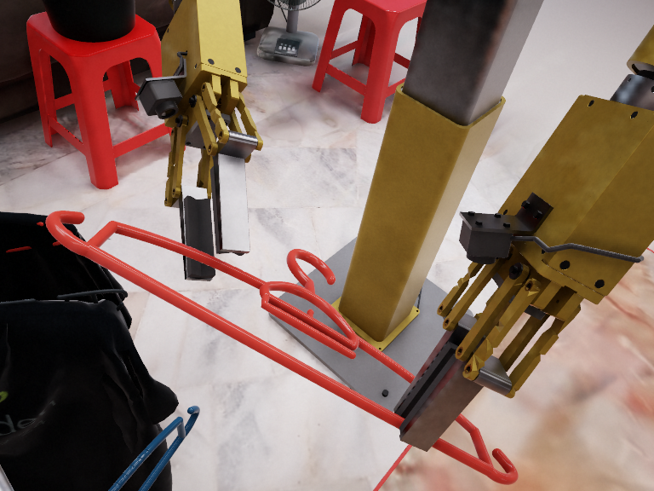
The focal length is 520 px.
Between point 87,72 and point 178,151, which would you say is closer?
point 178,151

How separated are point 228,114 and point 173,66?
0.081 metres

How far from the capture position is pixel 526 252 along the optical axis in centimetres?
29.0

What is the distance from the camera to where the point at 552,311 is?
28.6cm

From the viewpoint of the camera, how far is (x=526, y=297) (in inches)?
10.98

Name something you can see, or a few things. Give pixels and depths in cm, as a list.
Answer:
- red plastic stool [96, 60]: 145.2 cm
- blue hanger [130, 469]: 47.7 cm
- empty red hanger [307, 324]: 39.7 cm
- black hanger [87, 293]: 61.1 cm

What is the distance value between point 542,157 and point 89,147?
156.3cm

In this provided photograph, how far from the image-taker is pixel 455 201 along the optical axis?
112.6 centimetres

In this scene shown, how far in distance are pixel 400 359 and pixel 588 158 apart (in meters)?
1.188

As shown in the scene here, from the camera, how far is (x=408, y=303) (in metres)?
1.393

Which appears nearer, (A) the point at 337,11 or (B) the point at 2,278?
(B) the point at 2,278

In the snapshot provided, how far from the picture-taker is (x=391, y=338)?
143.5cm

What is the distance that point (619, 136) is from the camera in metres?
0.261

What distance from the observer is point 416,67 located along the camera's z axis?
90.3cm

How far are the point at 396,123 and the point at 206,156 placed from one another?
59.5cm

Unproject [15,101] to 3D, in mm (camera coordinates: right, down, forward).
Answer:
(-1041, -483, 1742)

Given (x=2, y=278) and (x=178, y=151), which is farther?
(x=2, y=278)

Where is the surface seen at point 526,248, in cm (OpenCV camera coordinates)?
(11.2, 0.2, 29.2)
